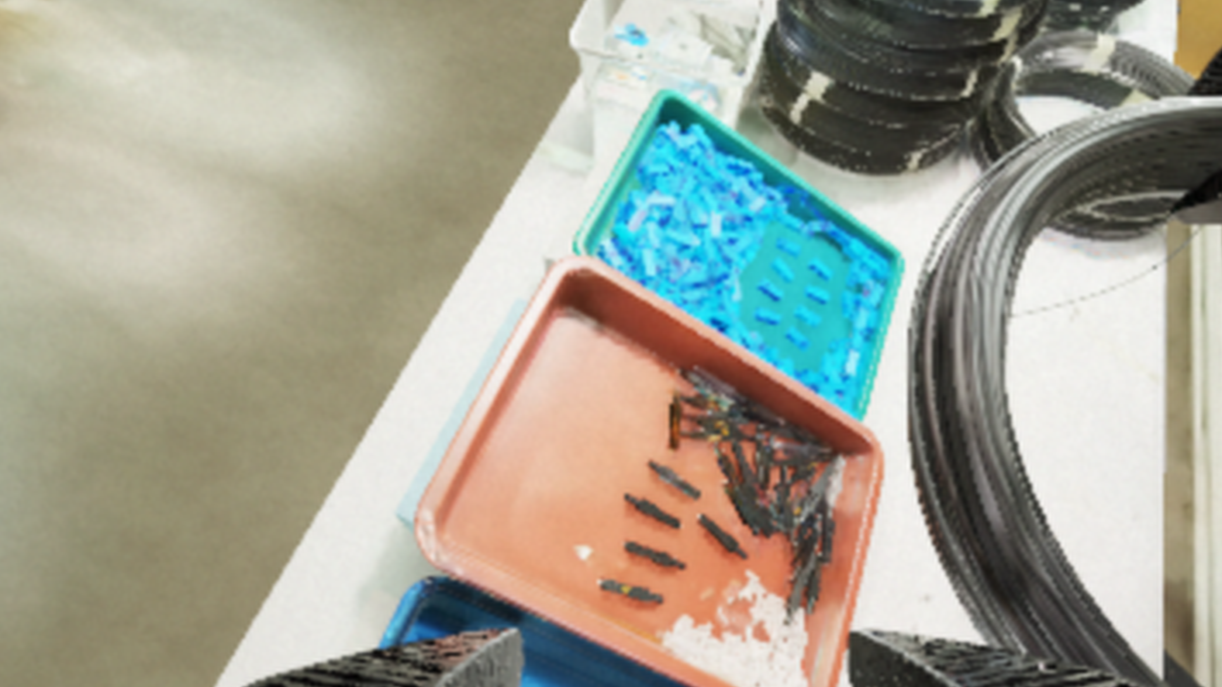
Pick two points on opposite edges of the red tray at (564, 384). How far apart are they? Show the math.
Actual span ≈ 27.1 cm
Opposite edges: (604, 648), (752, 352)
Apparent span = √((752 − 604)² + (648 − 352)²) = 331 px
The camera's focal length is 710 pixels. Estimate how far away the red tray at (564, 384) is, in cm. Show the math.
Distance = focal length × actual span / apparent span = 710 × 27.1 / 331 = 58.1 cm
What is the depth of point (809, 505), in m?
0.639
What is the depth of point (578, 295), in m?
0.602
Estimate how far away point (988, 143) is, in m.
0.839
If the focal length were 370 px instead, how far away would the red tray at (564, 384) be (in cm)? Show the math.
Distance = focal length × actual span / apparent span = 370 × 27.1 / 331 = 30.3 cm
